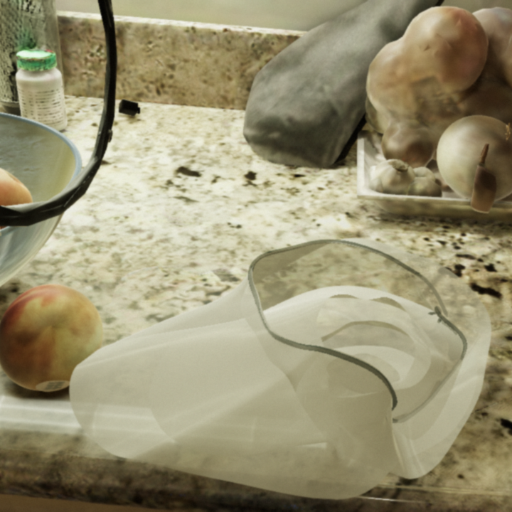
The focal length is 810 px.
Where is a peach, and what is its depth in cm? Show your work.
Location: (62, 331)
Edge pixels: (11, 379), (82, 293)
Size in the image = sqrt((82 - 11)^2 + (379 - 293)^2) = 112 px
Actual size: about 6.9 cm
Depth = focal length * actual size / size in the image = 810 * 6.9 / 112 = 49.9 cm
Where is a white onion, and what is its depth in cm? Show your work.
Location: (491, 146)
Edge pixels: (452, 123), (511, 192)
Size in the image = sqrt((511 - 452)^2 + (192 - 123)^2) = 91 px
Actual size: about 8.8 cm
Depth = focal length * actual size / size in the image = 810 * 8.8 / 91 = 78.3 cm
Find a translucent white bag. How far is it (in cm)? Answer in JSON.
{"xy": [294, 399], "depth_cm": 46.0}
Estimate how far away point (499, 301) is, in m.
0.685
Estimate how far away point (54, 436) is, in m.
0.508
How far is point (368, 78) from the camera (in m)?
0.853
